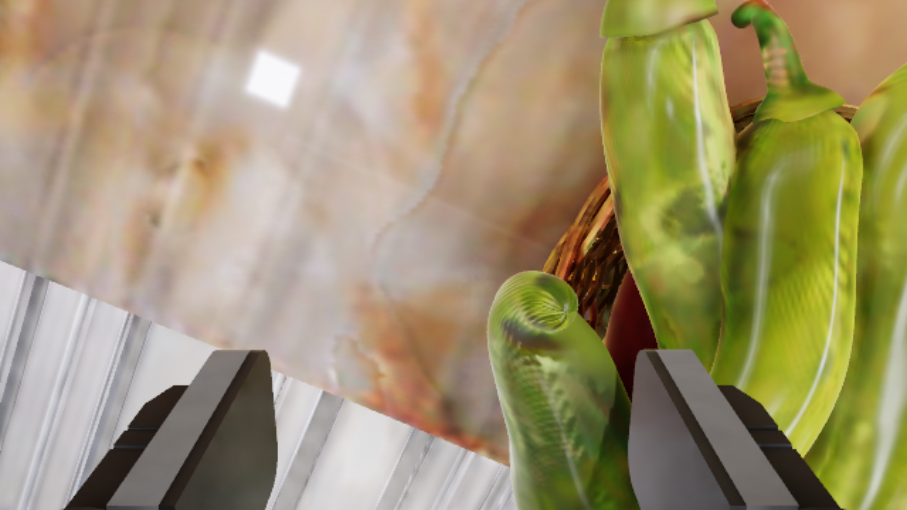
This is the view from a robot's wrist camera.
Give the up/down error between the gripper's forward axis and the green pepper located at <809, 187>, measured in the wrist camera view. In m, please. up: 0.010
How far is the green pepper located at <809, 187> from me, looking through this camera in m? 0.194
In the left-right direction, how far is the green pepper located at <809, 187> from the fingers in m? right: 0.090
Left or right: where is the spot at pixel <642, 284> relative to the jaws? right
